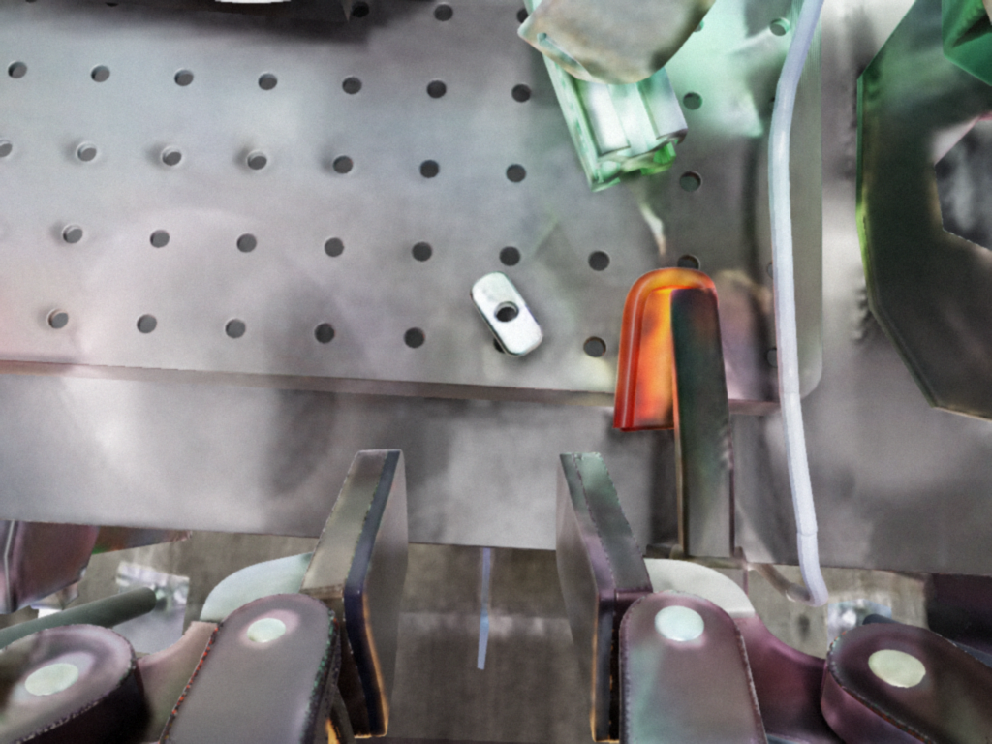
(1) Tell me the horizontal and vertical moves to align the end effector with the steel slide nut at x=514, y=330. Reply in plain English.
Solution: To face the steel slide nut at x=514, y=330 head-on, the hand should translate 0.3 inches to the right and 0.1 inches up.
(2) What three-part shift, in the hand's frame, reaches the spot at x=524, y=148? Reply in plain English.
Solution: My fingers reach the spot at x=524, y=148 once I move 0.4 inches to the right, 1.9 inches up and 4.5 inches forward.
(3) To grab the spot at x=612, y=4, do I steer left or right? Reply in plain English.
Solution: In the photo, the spot at x=612, y=4 is found to the right of the gripper.
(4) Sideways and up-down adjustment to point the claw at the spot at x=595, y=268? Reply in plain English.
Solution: Depth aside, aligning with the spot at x=595, y=268 needs a move of 1.2 inches to the right and 0.6 inches up.
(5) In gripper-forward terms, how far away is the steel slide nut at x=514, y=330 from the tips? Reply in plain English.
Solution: The gripper's remaining advance to be level with the steel slide nut at x=514, y=330 is 3.2 inches.
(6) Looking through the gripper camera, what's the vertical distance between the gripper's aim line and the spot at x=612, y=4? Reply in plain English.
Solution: The up/down offset of the spot at x=612, y=4 from the tool axis, in the gripper's frame, is 3.2 inches up.
